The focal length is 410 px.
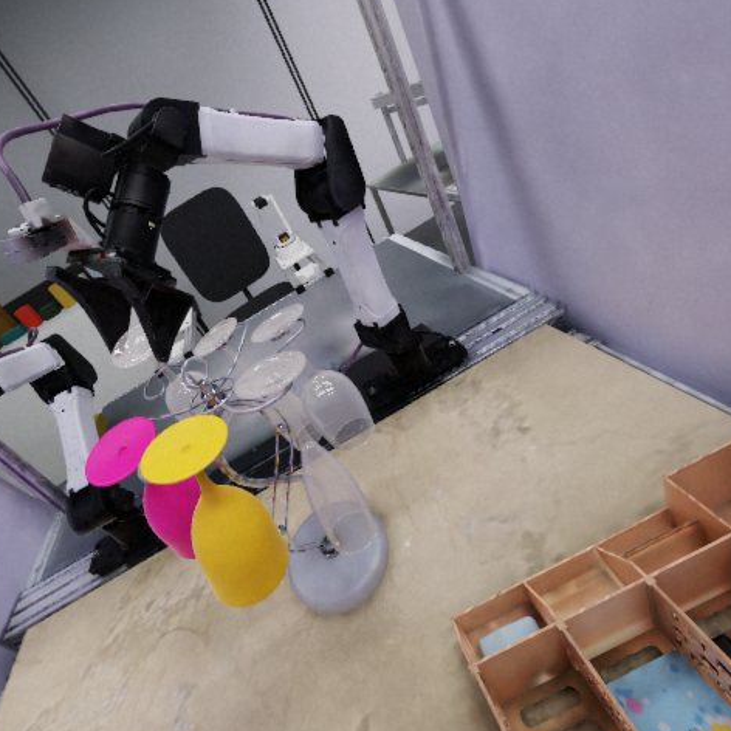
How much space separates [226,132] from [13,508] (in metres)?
0.98

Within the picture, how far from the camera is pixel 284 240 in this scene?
60.21 inches

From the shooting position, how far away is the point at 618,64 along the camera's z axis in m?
0.48

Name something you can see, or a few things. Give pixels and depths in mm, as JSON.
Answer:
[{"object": "clear wine glass", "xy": [321, 490], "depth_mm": 407}, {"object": "yellow wine glass", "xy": [234, 545], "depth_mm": 364}, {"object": "light brown file organizer", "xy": [666, 575], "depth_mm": 408}, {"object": "silver wine glass rack", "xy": [329, 589], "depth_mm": 559}]

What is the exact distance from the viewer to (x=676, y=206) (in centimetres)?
52.4

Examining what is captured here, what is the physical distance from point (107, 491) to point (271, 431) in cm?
32.1

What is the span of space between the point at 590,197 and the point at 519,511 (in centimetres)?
43.8

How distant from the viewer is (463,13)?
0.64 metres

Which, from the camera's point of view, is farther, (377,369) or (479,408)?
(377,369)

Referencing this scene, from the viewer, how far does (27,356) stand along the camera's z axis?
0.64 meters

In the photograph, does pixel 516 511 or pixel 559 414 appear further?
pixel 559 414

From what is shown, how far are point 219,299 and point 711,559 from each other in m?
2.18

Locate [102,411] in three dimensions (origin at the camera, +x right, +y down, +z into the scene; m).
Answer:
(-0.894, 0.148, 1.278)

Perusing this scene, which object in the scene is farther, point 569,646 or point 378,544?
point 378,544

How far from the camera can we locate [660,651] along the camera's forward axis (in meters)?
0.44

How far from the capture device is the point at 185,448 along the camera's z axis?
337 millimetres

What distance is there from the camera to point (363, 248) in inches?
25.06

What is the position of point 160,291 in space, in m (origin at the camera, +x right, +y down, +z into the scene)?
(-0.227, -0.081, 0.412)
